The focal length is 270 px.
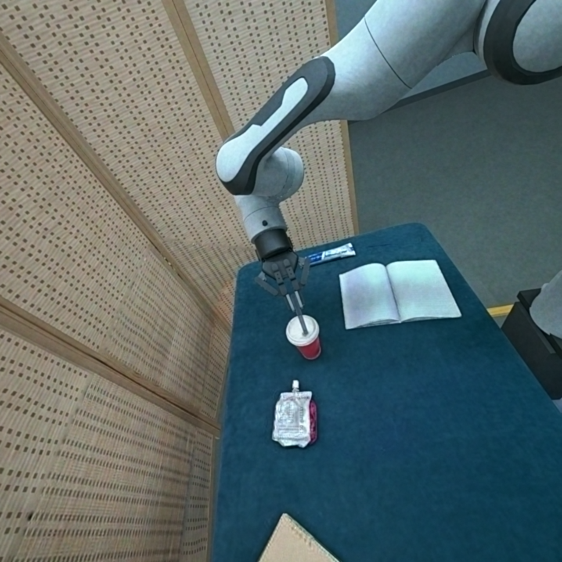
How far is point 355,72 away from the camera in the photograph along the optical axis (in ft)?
1.15

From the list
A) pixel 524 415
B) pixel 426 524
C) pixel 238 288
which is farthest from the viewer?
pixel 238 288

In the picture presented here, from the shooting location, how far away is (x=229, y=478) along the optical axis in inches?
23.86

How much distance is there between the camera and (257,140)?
0.42 metres

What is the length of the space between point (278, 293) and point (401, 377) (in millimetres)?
360

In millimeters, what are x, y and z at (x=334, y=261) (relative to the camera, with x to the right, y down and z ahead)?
(187, -67, 947)

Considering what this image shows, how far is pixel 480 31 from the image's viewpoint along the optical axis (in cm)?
30.5

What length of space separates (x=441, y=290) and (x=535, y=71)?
0.57 m

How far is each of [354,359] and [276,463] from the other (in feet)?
0.98

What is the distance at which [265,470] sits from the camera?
59.7 centimetres

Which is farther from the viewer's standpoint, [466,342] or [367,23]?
[466,342]

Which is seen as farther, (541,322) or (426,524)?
(541,322)

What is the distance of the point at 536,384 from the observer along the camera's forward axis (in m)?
0.56

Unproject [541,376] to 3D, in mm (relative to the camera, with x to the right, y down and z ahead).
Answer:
(651, 239, 676)

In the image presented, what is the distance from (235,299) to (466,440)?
72.9 cm

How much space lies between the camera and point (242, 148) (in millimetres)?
442

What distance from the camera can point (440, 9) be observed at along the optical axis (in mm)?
292

